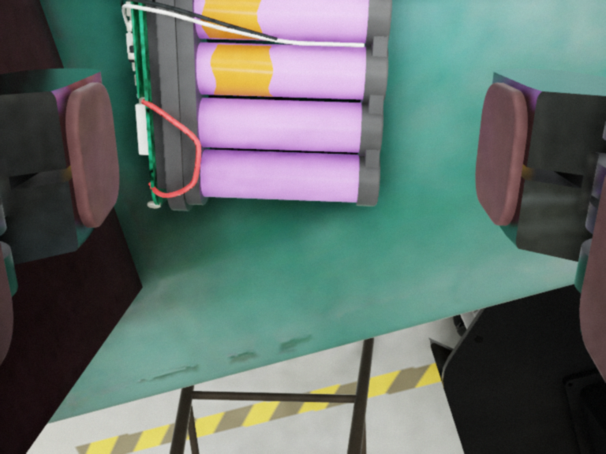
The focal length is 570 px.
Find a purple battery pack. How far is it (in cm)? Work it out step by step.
Position in the image: (190, 133)
Endpoints: (135, 105), (383, 105)
Size in pixels = 383 - 135 = 248 px
Real size ≈ 9.2 cm
Depth = focal length · real size / size in pixels = 570 · 9.2 / 248 = 21.1 cm
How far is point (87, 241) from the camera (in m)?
0.217
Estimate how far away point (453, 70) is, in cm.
22.1
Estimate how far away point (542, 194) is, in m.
0.114
